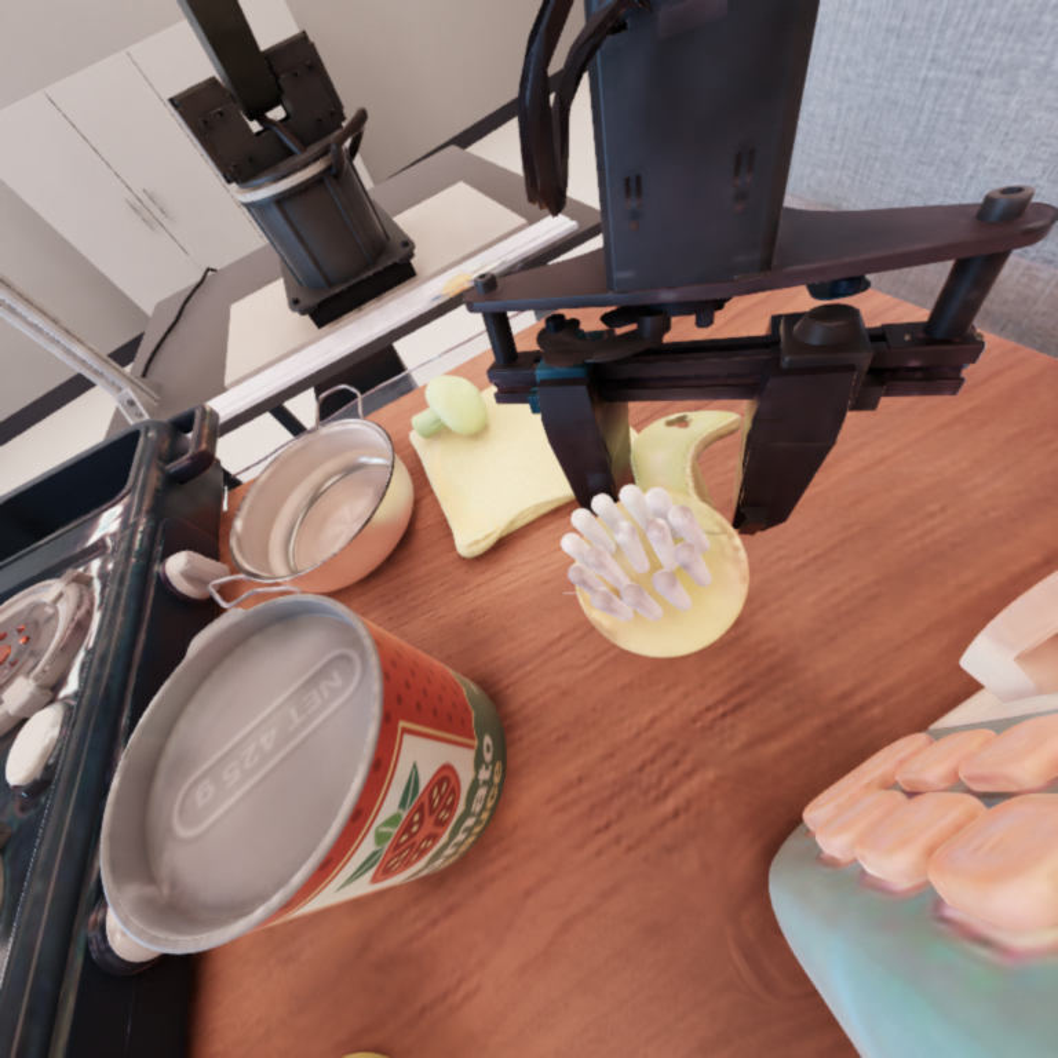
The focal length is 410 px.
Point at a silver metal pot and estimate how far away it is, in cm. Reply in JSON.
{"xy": [338, 466], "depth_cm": 25.1}
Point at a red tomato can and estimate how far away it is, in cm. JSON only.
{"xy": [305, 769], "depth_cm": 8.6}
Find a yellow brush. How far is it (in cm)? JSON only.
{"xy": [679, 599], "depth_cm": 8.8}
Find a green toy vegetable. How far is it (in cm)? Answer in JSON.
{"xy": [451, 407], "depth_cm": 20.7}
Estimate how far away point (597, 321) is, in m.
0.271
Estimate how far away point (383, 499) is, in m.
0.191
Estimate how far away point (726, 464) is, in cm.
18.4
